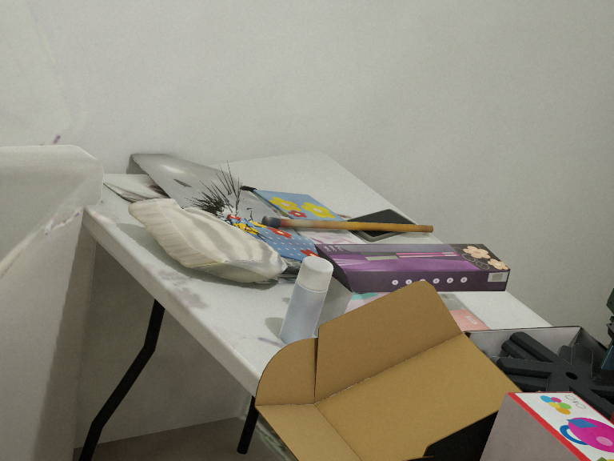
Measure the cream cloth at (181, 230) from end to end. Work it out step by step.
Physical size ≈ 28.3 cm
Edge pixels: (131, 203), (269, 278)
Size in the image = √((269 - 131)² + (278 - 203)²) = 157 px
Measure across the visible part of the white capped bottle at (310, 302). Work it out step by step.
Physical size ≈ 5.4 cm
Edge pixels: (291, 296), (322, 306)
Size in the image = √((322 - 291)² + (306 - 296)²) = 33 px
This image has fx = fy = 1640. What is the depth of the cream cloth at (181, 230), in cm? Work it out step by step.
Distance from the camera = focal length · physical size / size in the image = 1640 · 28.3 / 157 = 295.6 cm
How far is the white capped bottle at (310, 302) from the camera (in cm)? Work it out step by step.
Distance from the camera = focal length · physical size / size in the image = 1640 · 5.4 / 33 = 268.4 cm
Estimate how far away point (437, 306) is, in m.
2.591
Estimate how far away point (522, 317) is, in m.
3.066
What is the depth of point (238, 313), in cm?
276.3
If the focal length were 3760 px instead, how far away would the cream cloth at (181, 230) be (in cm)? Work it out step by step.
Distance from the camera = focal length · physical size / size in the image = 3760 · 28.3 / 157 = 677.8 cm
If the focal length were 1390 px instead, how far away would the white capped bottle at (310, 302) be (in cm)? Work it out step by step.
Distance from the camera = focal length · physical size / size in the image = 1390 · 5.4 / 33 = 227.5 cm
